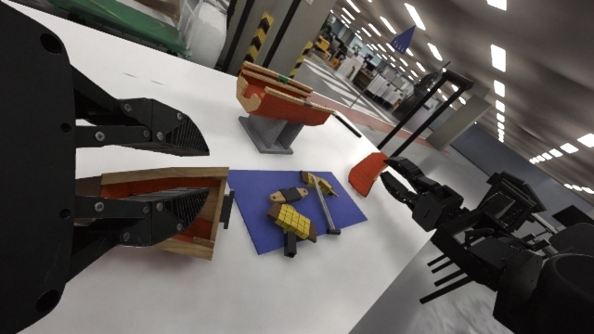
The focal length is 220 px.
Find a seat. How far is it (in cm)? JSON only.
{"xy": [303, 232], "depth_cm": 27.8}
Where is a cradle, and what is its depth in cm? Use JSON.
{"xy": [264, 139], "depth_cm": 40.1}
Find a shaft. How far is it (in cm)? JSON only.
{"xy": [330, 224], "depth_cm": 33.8}
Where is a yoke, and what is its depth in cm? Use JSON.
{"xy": [288, 196], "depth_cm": 32.5}
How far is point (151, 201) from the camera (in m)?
0.116
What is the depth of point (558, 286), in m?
0.250
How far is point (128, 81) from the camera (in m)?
0.335
